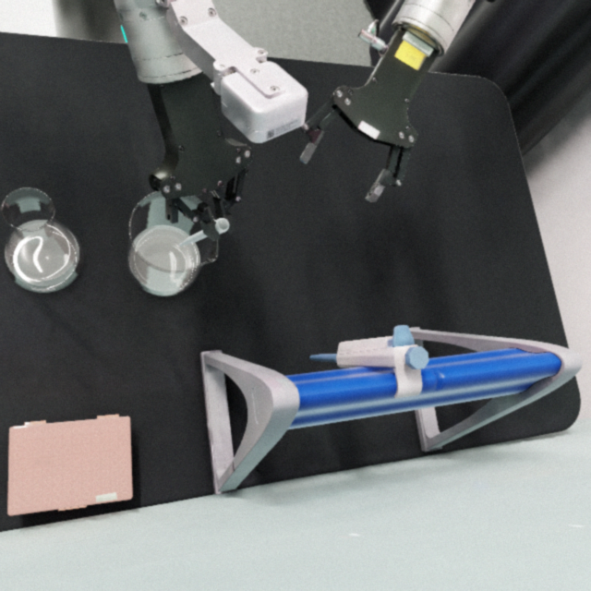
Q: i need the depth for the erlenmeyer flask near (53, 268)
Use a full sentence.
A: As far as I can tell, the erlenmeyer flask near (53, 268) is 59.0cm from the camera.
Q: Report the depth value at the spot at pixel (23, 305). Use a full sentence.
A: Looking through the camera, the spot at pixel (23, 305) is about 62.4cm away.
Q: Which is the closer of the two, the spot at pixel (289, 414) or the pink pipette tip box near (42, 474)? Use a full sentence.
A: Between the pink pipette tip box near (42, 474) and the spot at pixel (289, 414), the nearer to the camera turns out to be the spot at pixel (289, 414).
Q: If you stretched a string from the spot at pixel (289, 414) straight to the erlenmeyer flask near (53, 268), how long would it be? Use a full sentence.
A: The segment joining the spot at pixel (289, 414) and the erlenmeyer flask near (53, 268) has a length of 33.1cm.
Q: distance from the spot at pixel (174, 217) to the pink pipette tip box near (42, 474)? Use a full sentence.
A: The distance separating the spot at pixel (174, 217) and the pink pipette tip box near (42, 474) is roughly 29.0cm.
